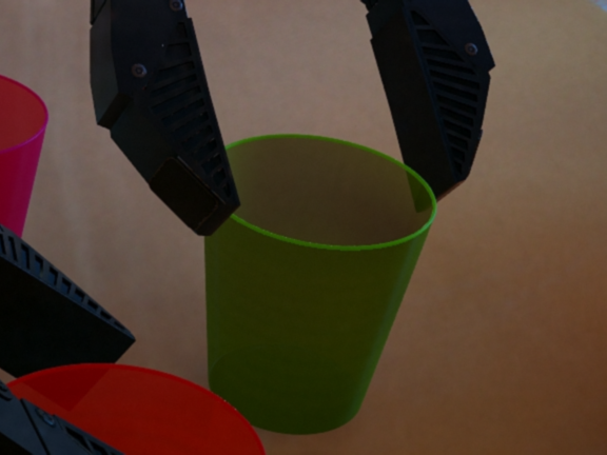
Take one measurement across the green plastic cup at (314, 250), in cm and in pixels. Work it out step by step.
Actual span ≈ 10.3 cm
Opposite edges: (274, 431), (339, 140)
Span in pixels = √((339 - 274)² + (431 - 140)²) = 298 px
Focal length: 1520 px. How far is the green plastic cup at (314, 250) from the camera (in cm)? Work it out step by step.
Distance = focal length · actual span / span in pixels = 1520 · 10.3 / 298 = 52.5 cm
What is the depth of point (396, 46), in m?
0.513
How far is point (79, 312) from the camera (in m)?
0.395
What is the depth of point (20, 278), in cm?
38.2
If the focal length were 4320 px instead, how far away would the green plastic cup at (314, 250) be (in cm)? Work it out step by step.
Distance = focal length · actual span / span in pixels = 4320 · 10.3 / 298 = 149.3 cm
